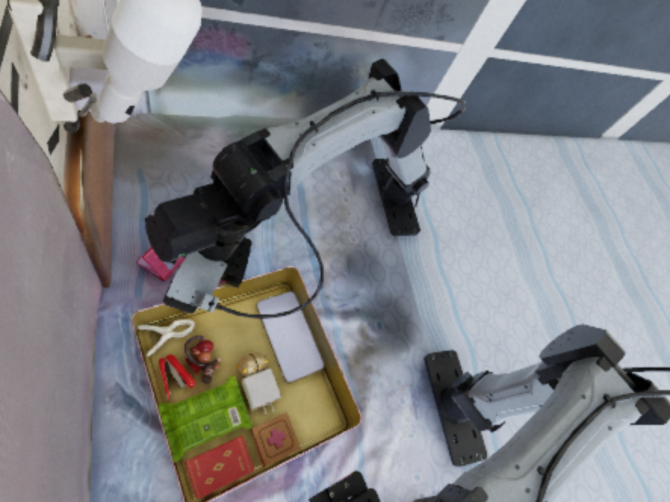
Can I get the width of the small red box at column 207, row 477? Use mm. Approx. 54 mm.
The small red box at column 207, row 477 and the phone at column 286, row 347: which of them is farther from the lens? The phone.
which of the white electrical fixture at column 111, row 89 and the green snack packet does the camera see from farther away The green snack packet.
